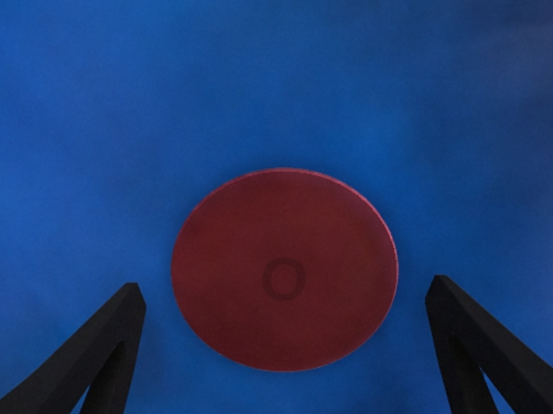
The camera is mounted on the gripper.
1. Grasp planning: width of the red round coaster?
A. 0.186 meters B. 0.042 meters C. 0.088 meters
C. 0.088 meters
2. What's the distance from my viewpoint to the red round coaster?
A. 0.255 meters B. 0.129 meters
B. 0.129 meters
